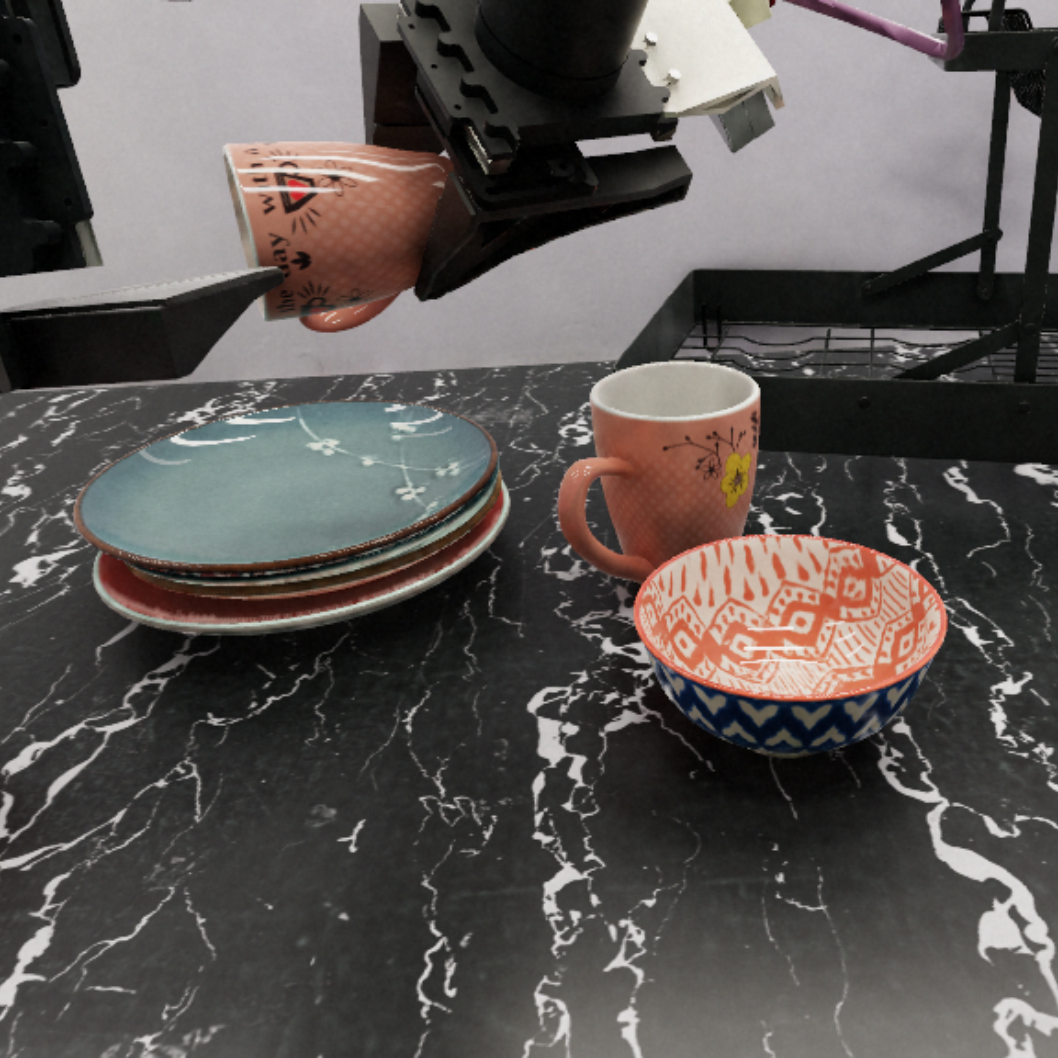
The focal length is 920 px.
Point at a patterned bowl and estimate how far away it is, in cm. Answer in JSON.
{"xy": [827, 649], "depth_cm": 39.6}
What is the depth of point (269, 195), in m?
0.344
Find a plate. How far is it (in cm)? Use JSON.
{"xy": [393, 550], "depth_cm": 43.3}
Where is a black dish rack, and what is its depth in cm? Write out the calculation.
Pixel: (937, 417)
Opposite edges: (999, 462), (1020, 7)
Size in pixels = sqrt((1020 - 999)^2 + (462 - 7)^2) = 455 px
True size: about 24.7 cm
Depth = focal length * true size / size in pixels = 920 * 24.7 / 455 = 49.9 cm
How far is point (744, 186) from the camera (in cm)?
78.8
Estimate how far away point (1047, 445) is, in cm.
53.9
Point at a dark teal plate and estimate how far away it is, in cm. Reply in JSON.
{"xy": [373, 465], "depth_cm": 54.5}
